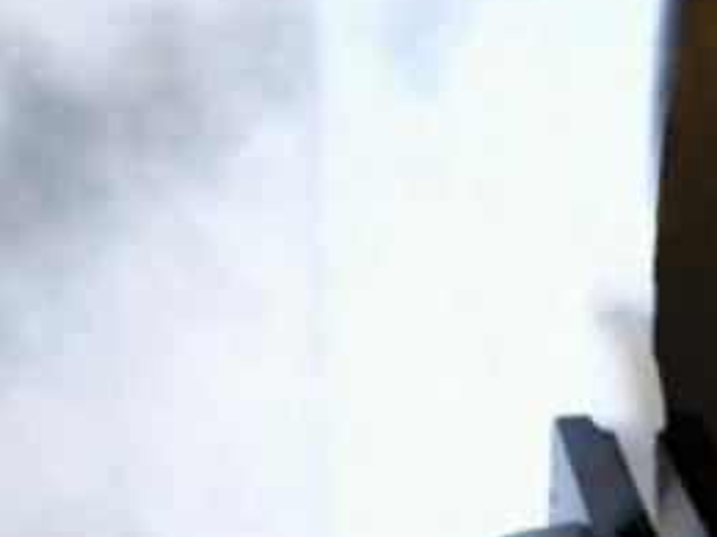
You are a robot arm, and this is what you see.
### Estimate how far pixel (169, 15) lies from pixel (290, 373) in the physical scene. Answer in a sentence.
The distance from pixel (290, 373) to pixel (169, 15) is 2.6 inches.

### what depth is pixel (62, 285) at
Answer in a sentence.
In camera coordinates, pixel (62, 285) has a depth of 9.0 inches.

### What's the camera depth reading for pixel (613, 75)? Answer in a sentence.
The distance from the camera to pixel (613, 75) comes out to 6.7 inches.

